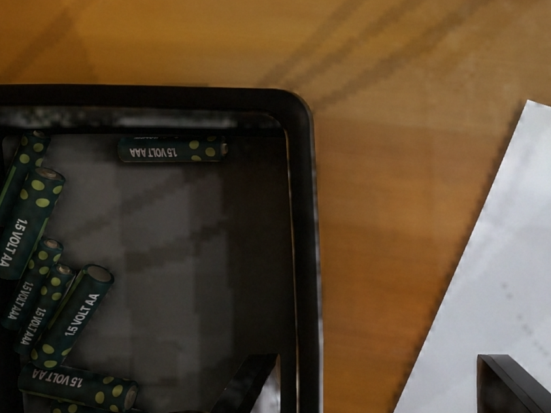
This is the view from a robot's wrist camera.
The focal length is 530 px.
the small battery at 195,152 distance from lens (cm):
21
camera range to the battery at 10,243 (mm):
224
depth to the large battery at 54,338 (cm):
23
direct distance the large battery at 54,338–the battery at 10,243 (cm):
4
